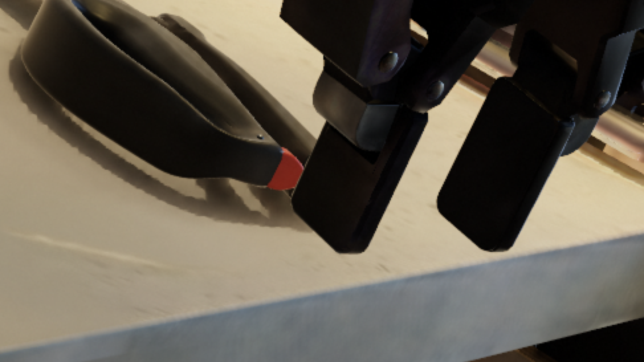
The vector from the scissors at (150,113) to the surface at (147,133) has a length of 5mm.
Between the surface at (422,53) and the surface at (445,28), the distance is 7mm.
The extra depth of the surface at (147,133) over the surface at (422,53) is 137mm.
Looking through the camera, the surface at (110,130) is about 635mm away.
